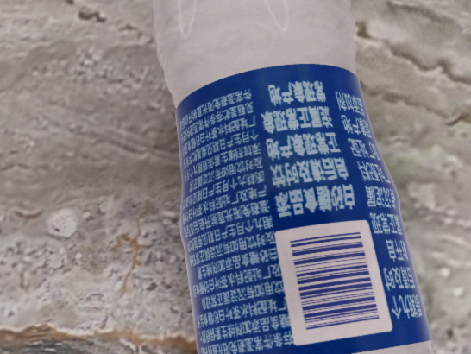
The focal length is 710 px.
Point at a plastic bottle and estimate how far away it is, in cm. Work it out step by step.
Location: (241, 40)
Edges: (181, 168), (375, 141)
Size in the image = sqrt((375 - 181)^2 + (168 - 141)^2) = 196 px
True size: about 5.6 cm
Depth = focal length * true size / size in the image = 710 * 5.6 / 196 = 20.3 cm
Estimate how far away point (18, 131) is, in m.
0.267
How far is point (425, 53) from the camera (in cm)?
25.9
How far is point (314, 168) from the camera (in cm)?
18.4
